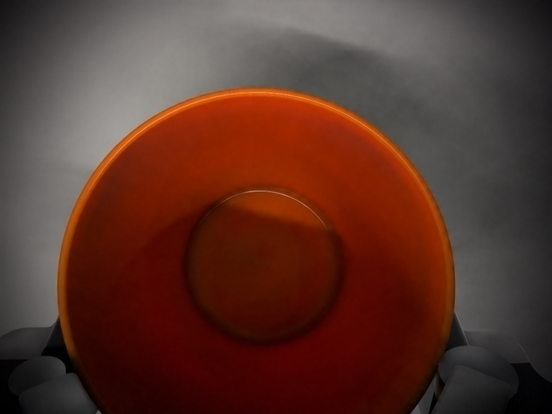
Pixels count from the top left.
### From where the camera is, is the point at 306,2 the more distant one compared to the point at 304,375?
yes

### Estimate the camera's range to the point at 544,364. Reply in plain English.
Looks like 10.7 inches.

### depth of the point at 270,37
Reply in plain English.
That's 8.0 inches.

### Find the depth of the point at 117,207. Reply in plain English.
It's about 5.3 inches away.

